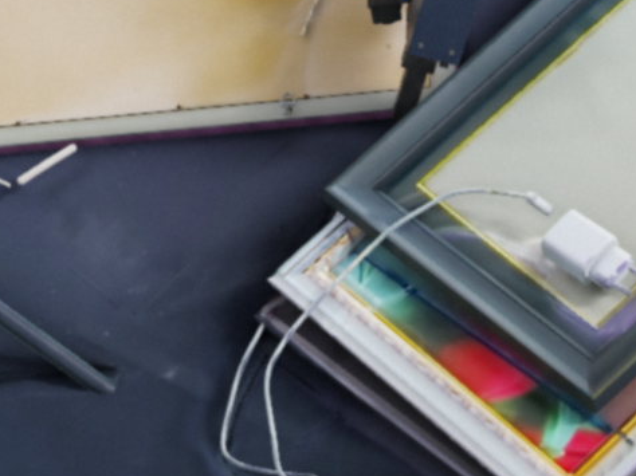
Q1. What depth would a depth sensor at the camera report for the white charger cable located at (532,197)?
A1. The depth is 14.4 feet.

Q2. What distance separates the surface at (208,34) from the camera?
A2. Around 15.3 feet.

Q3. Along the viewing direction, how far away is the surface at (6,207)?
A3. Approximately 15.1 feet.

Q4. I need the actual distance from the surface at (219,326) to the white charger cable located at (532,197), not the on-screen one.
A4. Just about 1.0 feet.

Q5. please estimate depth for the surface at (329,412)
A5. It's about 14.5 feet away.

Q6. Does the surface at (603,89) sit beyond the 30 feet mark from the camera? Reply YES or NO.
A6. NO

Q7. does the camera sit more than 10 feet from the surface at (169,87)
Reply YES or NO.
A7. YES

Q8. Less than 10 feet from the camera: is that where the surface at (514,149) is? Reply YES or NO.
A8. NO

